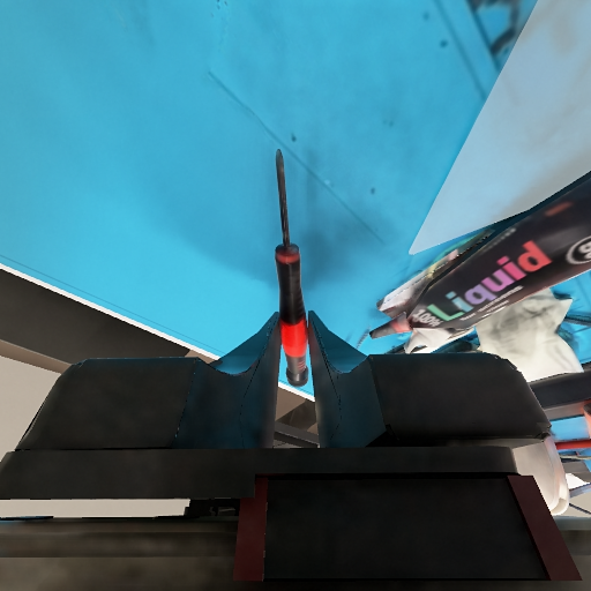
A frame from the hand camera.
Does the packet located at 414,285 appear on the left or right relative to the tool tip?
Right.
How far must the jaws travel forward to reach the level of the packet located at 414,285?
0.6 in.
